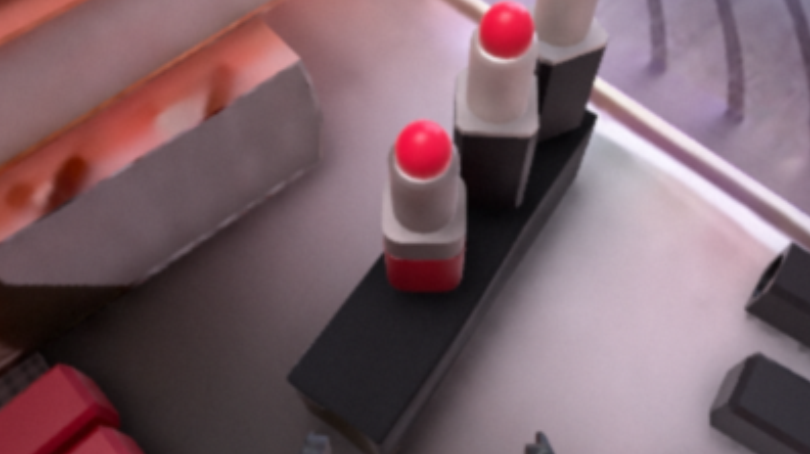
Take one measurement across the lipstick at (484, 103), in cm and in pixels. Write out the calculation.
Actual span: about 2.1 cm
Opposite edges: (454, 103), (537, 105)
Apparent span = sqrt((537 - 454)^2 + (105 - 103)^2) = 83 px
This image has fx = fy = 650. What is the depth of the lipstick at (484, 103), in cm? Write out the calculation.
Depth = focal length * actual span / apparent span = 650 * 2.1 / 83 = 16.4 cm
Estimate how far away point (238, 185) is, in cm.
22.1
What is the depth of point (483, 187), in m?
0.179
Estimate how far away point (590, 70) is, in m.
0.180
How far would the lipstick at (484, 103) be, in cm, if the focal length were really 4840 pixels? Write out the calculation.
Depth = focal length * actual span / apparent span = 4840 * 2.1 / 83 = 122.5 cm
